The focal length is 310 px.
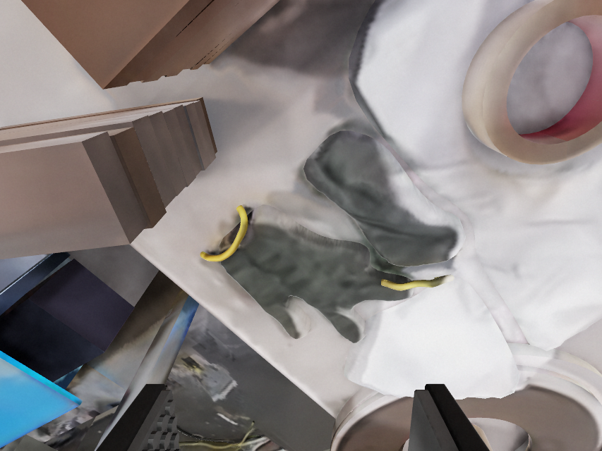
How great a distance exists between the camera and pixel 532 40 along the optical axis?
0.20 metres

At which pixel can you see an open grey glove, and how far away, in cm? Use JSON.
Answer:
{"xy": [283, 261], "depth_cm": 31.8}

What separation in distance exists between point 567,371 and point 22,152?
54.7cm

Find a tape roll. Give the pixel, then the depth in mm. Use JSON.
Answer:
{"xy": [498, 57], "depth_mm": 202}

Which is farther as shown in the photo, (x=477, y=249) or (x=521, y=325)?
(x=521, y=325)

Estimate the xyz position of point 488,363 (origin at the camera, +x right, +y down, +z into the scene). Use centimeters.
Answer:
(21.2, 15.6, 35.3)

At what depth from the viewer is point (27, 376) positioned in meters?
0.24

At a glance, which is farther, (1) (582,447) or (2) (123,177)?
(1) (582,447)

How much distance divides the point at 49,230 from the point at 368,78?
0.22m

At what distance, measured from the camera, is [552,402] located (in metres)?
0.40

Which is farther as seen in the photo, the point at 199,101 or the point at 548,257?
the point at 548,257

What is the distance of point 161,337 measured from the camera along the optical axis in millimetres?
652

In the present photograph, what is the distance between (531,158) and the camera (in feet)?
0.77

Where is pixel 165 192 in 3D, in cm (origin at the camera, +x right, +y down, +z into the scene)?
(-7.3, -1.8, 17.0)

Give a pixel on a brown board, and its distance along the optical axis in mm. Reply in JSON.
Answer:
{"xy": [70, 194], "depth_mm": 127}

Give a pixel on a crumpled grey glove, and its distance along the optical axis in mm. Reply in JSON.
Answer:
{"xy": [363, 187], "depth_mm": 257}

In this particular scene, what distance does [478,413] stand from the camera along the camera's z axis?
41.4 cm

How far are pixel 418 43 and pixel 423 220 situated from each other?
0.14 metres

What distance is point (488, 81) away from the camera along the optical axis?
0.21 m

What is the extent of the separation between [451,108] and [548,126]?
0.08 m

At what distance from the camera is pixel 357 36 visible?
0.23 m

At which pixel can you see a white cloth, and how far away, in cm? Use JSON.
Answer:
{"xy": [441, 329], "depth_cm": 36.2}
